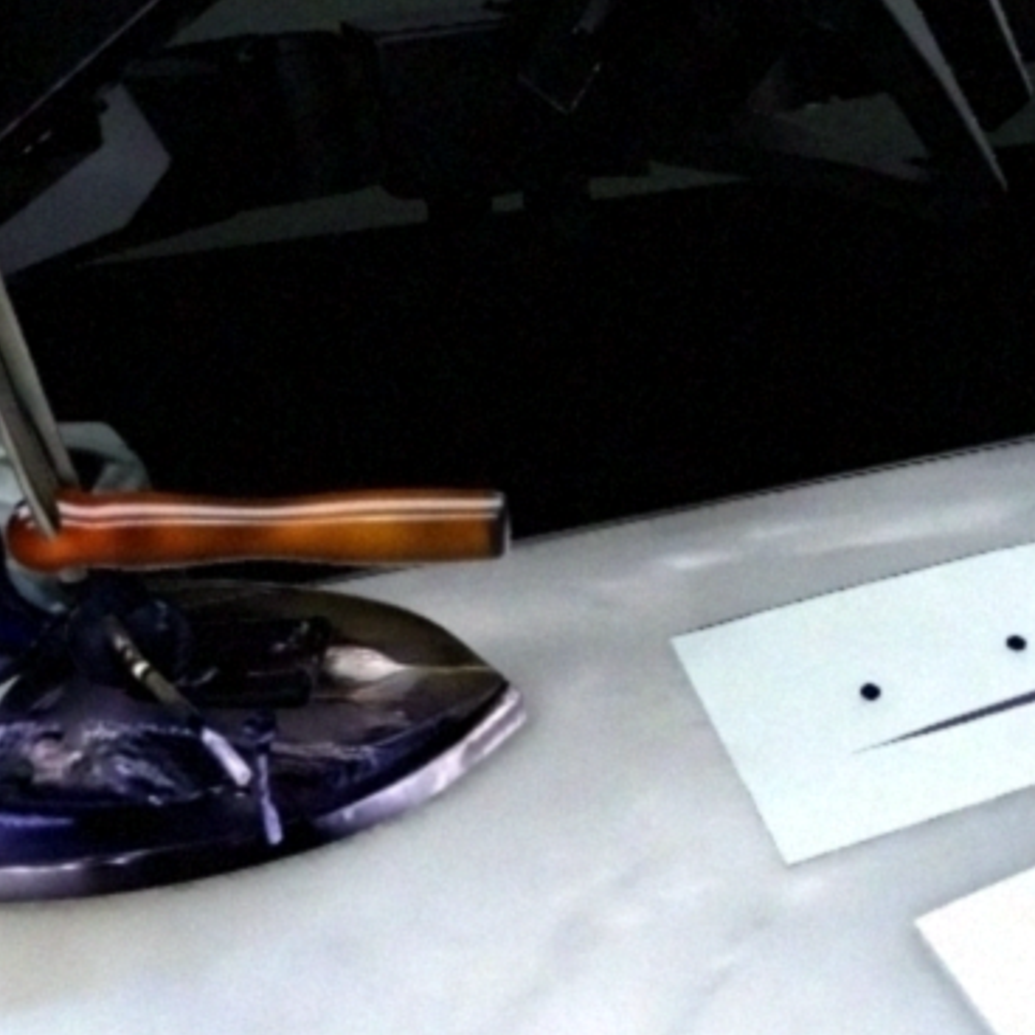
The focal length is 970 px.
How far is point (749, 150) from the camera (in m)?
0.22
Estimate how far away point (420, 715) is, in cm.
40.3
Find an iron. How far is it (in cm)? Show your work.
Pixel: (291, 721)
Endpoints: (17, 564), (508, 543)
Size in the image = sqrt((508 - 17)^2 + (564 - 543)^2) = 491 px
True size: about 18.4 cm
Distance from the camera = focal length * true size / size in the image = 970 * 18.4 / 491 = 36.4 cm
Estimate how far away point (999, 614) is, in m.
0.48
